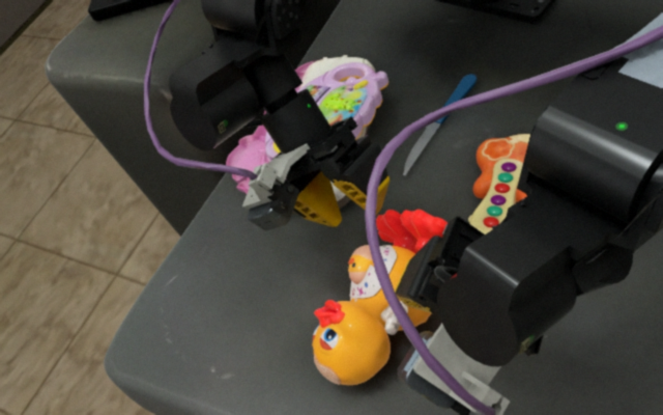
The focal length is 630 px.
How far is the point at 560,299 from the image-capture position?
35.6cm

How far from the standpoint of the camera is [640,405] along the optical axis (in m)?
0.577

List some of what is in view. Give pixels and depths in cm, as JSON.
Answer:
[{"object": "yellow toy duck", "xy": [358, 347], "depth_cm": 61.1}, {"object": "blue handled knife", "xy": [432, 129], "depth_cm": 84.8}]

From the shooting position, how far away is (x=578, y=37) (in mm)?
883

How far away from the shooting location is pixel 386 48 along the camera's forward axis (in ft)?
3.228

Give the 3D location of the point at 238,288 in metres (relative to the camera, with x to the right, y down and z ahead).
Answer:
(-0.116, 0.101, 0.781)

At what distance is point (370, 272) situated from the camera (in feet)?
2.087

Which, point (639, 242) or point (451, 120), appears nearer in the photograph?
point (639, 242)

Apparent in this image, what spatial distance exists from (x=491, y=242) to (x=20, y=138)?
6.017 feet

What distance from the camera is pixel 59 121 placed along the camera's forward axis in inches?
72.94

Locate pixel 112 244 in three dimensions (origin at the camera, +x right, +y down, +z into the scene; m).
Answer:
(-0.523, 0.088, 1.496)

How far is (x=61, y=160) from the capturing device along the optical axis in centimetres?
174.2

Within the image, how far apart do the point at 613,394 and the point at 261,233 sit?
1.480 ft

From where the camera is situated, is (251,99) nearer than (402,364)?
No

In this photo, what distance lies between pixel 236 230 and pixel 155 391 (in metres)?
0.227

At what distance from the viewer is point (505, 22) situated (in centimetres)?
94.5

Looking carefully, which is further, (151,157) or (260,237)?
(151,157)

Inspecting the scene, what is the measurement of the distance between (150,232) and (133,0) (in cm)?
68.1
